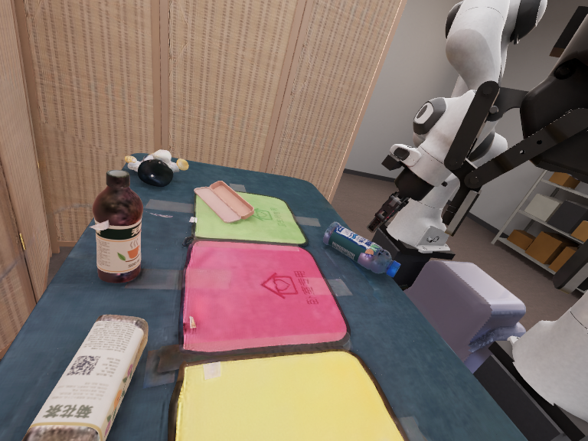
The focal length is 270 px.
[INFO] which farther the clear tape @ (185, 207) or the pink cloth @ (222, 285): clear tape
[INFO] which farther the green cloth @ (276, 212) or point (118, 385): green cloth @ (276, 212)
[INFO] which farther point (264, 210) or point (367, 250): point (264, 210)
